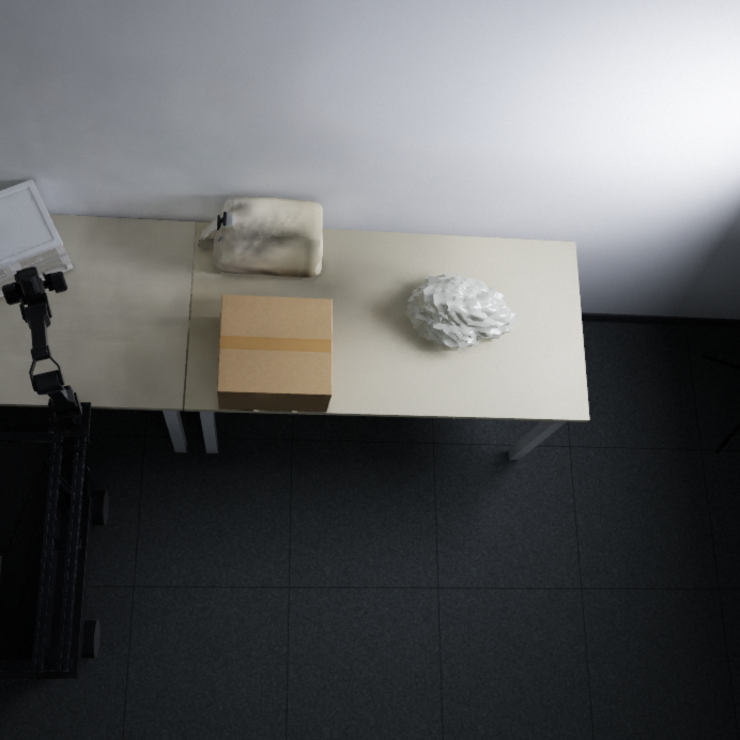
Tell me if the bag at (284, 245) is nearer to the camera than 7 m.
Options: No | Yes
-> Yes
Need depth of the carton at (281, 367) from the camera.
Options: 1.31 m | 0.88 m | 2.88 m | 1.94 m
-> 2.88 m
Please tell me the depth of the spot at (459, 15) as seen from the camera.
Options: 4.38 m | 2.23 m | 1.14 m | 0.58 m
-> 2.23 m
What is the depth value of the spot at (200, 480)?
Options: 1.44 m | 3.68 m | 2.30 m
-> 3.68 m
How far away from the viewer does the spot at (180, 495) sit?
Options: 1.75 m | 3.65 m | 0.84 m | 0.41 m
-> 3.65 m
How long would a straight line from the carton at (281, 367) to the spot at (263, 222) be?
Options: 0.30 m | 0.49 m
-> 0.49 m
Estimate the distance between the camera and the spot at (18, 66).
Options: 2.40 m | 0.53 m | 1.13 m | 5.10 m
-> 2.40 m
